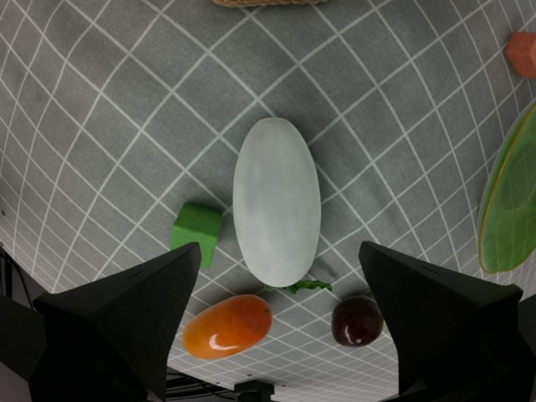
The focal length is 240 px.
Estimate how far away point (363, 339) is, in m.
0.218
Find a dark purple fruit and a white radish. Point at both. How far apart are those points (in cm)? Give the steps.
Dark purple fruit: at (360, 324), depth ≈ 21.6 cm
White radish: at (279, 155), depth ≈ 12.6 cm
Offset across the image ≈ 17.6 cm
Depth offset = 21.6 − 12.6 = 9.0 cm
Distance = √(offset across the image² + depth offset²) = √(17.6² + 9.0²) = 19.8 cm
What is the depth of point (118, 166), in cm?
17.7
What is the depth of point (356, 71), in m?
0.148
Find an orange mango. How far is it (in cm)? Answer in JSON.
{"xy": [223, 337], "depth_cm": 20.1}
